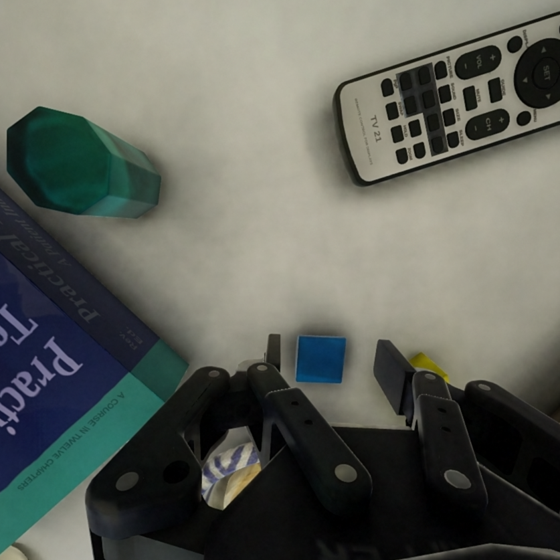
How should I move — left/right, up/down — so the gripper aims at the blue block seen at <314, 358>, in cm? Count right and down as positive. -0.6, 0.9
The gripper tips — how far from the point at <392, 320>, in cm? 5.0
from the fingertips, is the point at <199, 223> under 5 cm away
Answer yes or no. No
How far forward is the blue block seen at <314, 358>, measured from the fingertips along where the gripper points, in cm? 0.5
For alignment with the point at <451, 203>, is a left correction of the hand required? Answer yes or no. No
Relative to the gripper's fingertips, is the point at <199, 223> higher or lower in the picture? Higher
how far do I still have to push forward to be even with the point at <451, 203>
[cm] 2.3
